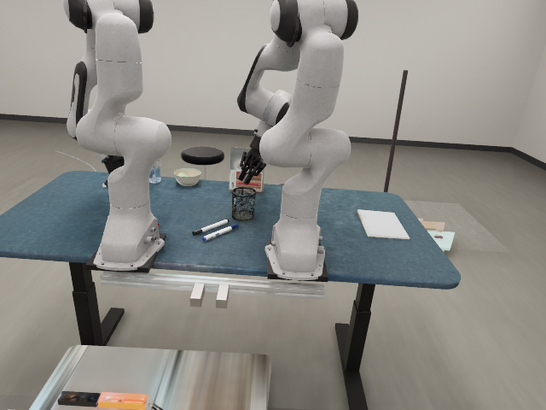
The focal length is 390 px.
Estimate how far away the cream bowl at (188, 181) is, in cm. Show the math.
Real size ≈ 10.6 cm
Opposite edges: (175, 177), (200, 177)
Size in the image = 200 - 175 = 25 px
Depth = focal length * real size / size in the image = 390 * 10.6 / 25 = 165.4 cm
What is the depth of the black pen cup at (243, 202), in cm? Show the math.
Real size ≈ 12.8 cm
Opposite edges: (243, 187), (243, 221)
Size in the image = 221 - 187 = 34 px
Depth = focal length * real size / size in the image = 390 * 12.8 / 34 = 146.8 cm
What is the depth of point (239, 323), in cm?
199.6
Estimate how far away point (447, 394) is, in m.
1.677
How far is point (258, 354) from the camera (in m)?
1.570
